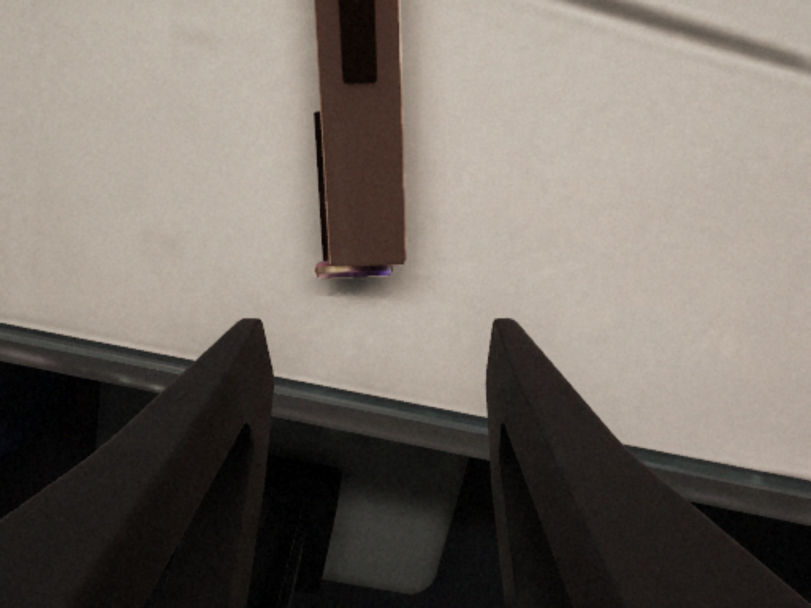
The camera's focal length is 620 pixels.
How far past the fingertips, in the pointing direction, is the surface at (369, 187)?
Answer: about 1.2 in
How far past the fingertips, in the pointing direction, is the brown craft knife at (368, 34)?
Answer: about 1.6 in
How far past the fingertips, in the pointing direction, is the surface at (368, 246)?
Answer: about 1.0 in
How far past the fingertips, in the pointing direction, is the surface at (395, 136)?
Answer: about 1.3 in
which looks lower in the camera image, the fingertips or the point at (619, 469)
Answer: the point at (619, 469)
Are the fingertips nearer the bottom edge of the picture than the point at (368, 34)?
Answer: yes
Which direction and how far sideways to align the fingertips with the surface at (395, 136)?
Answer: 0.1 in to the right
